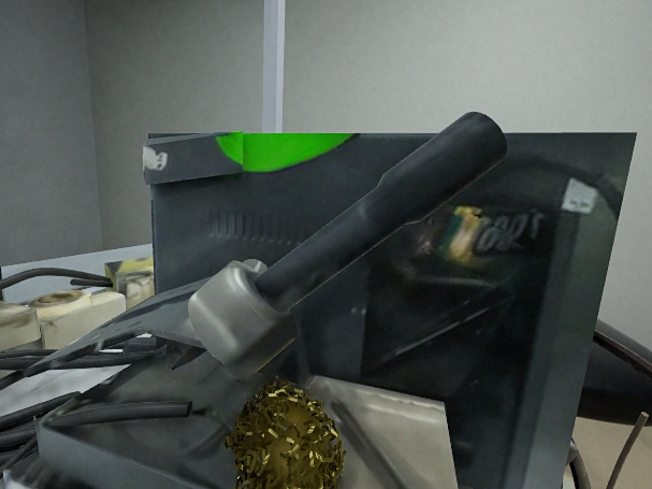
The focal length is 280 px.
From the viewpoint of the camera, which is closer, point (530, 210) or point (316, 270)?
point (316, 270)

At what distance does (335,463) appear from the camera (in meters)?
0.086

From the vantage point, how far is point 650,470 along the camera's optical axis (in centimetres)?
98.7

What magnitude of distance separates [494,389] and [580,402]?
2.227 ft

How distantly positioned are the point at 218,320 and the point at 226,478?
57 millimetres

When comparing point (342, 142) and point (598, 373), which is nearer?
point (342, 142)

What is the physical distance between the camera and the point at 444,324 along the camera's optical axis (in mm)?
134

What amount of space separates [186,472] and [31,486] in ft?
0.235

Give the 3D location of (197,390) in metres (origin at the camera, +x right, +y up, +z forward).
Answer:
(-0.058, -0.066, 0.126)

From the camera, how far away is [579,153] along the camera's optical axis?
113mm

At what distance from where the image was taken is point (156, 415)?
0.361 feet

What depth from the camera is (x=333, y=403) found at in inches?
5.21

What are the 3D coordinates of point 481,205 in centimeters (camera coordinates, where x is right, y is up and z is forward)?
(6.8, 1.7, 12.3)

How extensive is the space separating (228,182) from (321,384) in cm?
11.7

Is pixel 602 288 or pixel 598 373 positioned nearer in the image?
pixel 602 288

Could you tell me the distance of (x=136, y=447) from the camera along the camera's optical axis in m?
0.100

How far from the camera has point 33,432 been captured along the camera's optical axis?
139 mm
